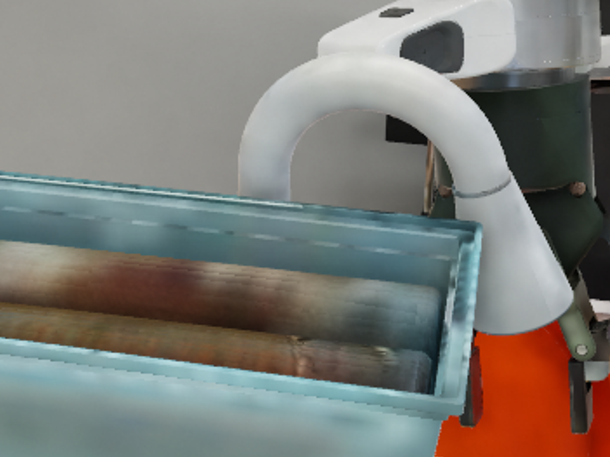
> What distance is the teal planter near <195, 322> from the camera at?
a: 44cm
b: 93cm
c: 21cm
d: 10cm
a
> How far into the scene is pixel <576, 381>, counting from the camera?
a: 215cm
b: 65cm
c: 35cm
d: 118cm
b
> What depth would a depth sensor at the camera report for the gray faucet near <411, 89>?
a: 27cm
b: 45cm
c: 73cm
b
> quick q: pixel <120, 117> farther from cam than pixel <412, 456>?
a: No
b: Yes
b
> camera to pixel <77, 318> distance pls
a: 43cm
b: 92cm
a
